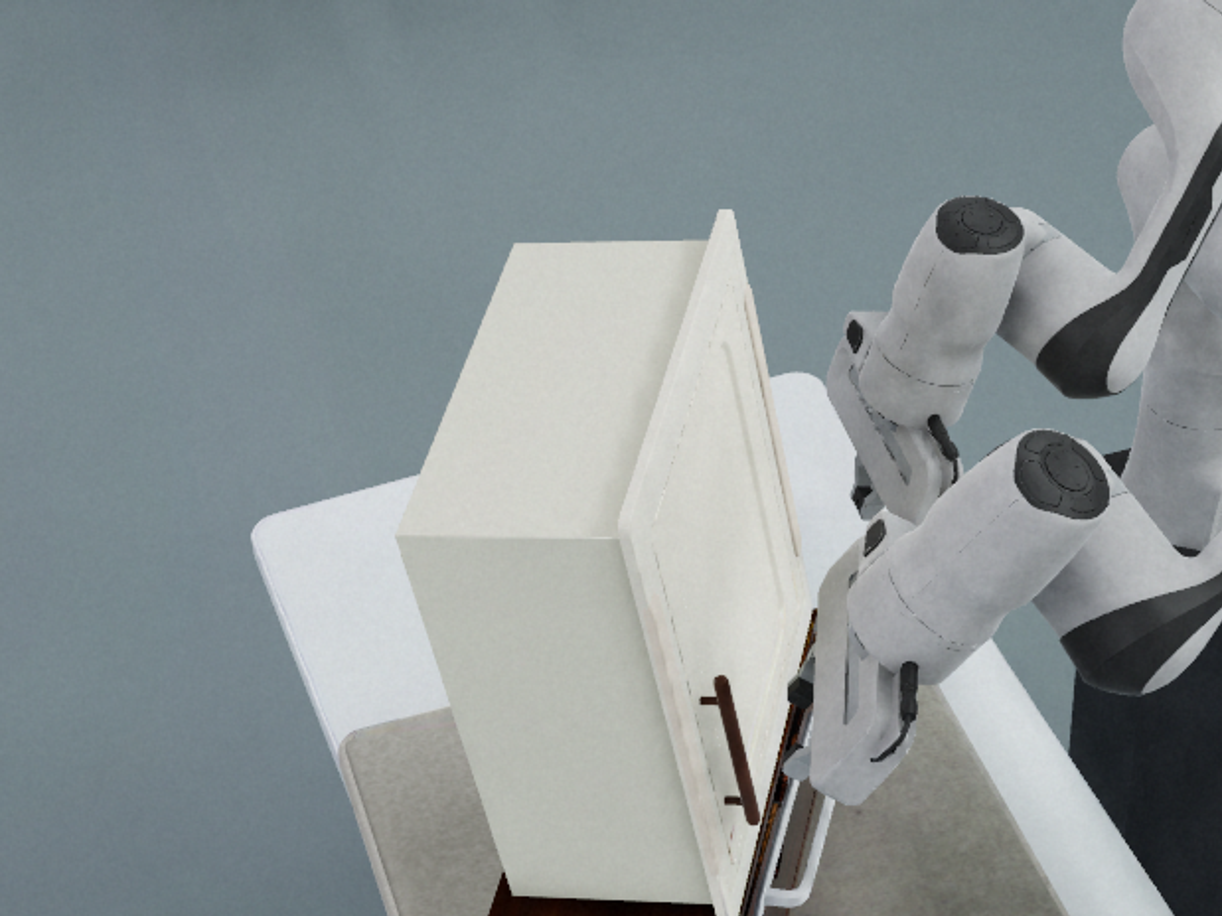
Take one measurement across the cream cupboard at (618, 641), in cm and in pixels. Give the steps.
Physical span ≈ 47.9 cm
Edges: (539, 243), (671, 901)
Apparent span = √((671 − 539)² + (901 − 243)²) = 671 px
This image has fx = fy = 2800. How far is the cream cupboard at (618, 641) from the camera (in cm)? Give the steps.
Depth = focal length × physical span / apparent span = 2800 × 47.9 / 671 = 199.9 cm
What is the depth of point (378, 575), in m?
2.671
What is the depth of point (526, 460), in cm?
184.4
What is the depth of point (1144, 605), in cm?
180.0
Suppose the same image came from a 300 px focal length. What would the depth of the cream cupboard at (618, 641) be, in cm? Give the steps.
Depth = focal length × physical span / apparent span = 300 × 47.9 / 671 = 21.4 cm
